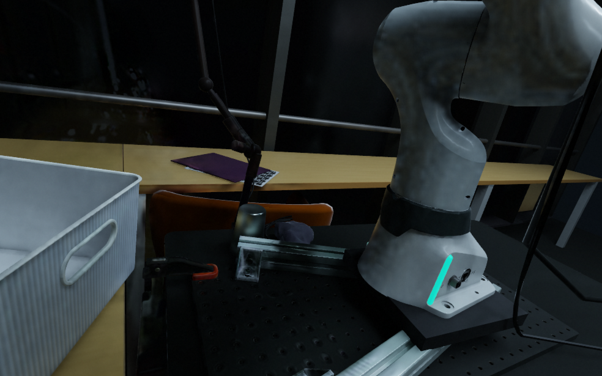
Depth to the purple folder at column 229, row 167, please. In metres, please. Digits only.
1.114

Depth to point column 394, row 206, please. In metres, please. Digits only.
0.408

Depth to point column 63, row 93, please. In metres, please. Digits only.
1.107

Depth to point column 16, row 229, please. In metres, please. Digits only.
0.484

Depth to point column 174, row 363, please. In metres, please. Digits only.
0.343

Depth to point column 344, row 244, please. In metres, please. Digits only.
0.687

